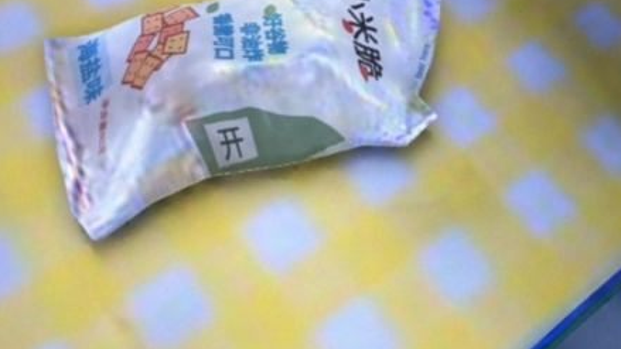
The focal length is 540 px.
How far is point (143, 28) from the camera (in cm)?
23.1
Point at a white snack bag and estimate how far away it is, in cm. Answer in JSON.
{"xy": [113, 122], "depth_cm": 22.0}
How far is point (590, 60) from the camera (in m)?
0.29
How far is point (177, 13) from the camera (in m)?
0.23
